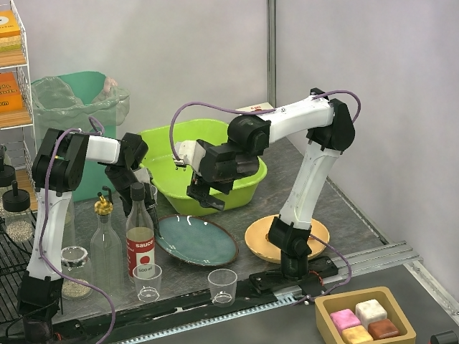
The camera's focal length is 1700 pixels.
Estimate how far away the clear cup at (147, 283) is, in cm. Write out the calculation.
Physical size: about 8.9 cm
Edges: (147, 263), (147, 302)
Size in the image = 302 - 263 = 39 px
Distance = focal length * physical size / size in the image = 1700 * 8.9 / 39 = 387.9 cm
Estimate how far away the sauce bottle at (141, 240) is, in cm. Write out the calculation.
Physical size: about 6.3 cm
Edges: (126, 241), (154, 240)
Size in the image = sqrt((154 - 126)^2 + (241 - 240)^2) = 28 px
Distance = focal length * physical size / size in the image = 1700 * 6.3 / 28 = 382.5 cm
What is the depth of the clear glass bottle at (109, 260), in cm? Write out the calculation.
Physical size: about 6.8 cm
Edges: (91, 262), (122, 260)
Size in the image = sqrt((122 - 91)^2 + (262 - 260)^2) = 31 px
Distance = focal length * physical size / size in the image = 1700 * 6.8 / 31 = 372.9 cm
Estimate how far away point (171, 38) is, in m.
4.390
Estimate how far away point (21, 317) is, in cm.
364.0
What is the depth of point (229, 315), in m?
3.778
